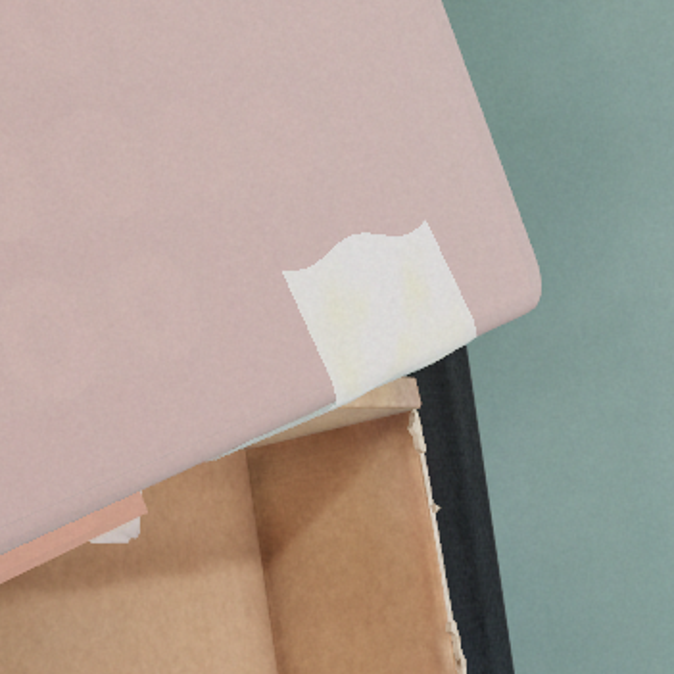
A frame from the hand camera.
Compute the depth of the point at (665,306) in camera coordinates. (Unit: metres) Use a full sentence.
From the viewpoint of this photo, the point at (665,306) is 0.596m away.
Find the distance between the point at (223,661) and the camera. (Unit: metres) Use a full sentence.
The depth at the point at (223,661) is 0.240m.
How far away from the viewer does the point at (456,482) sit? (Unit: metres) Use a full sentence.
The distance from the camera to the point at (456,482) comes out to 0.313m.
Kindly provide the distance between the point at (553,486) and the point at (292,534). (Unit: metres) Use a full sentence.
The point at (292,534) lies at a distance from the point at (553,486) of about 0.393m.
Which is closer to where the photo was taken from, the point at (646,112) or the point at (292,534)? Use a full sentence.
Measured from the camera, the closer of the point at (646,112) and the point at (292,534) is the point at (292,534).
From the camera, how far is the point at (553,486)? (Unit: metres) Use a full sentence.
The depth of the point at (553,486) is 0.625m.
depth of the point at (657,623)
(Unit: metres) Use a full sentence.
The range from the camera to the point at (657,623) is 0.586m.
